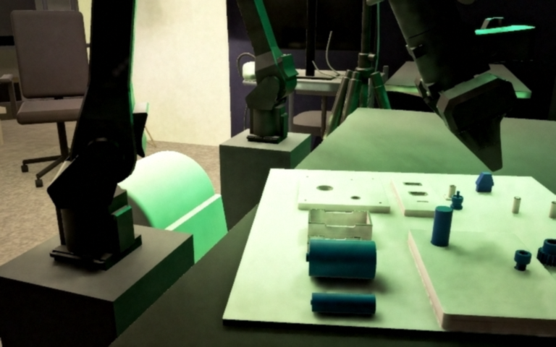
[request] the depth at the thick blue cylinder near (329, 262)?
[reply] 41.4 centimeters.
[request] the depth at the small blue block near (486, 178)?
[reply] 63.2 centimeters.
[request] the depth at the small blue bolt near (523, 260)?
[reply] 41.1 centimeters.
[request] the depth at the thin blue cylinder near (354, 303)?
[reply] 37.1 centimeters.
